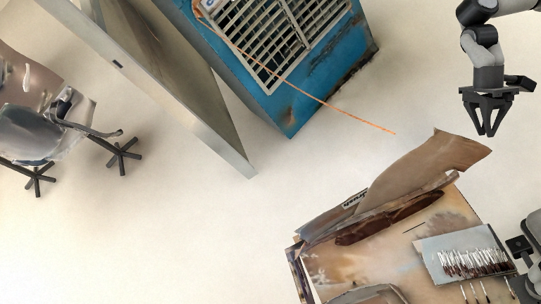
Distance of the office chair at (37, 130) relative to the large brown cardboard sheet at (446, 148)? Give it in metres. Just the number.

1.87

Are the camera and the office chair at (37, 130) more than 1 m apart? Return a boolean.

True

I'd like to know which is nearer the camera: the large brown cardboard sheet at (446, 148) or the spot at pixel (190, 83).

large brown cardboard sheet at (446, 148)

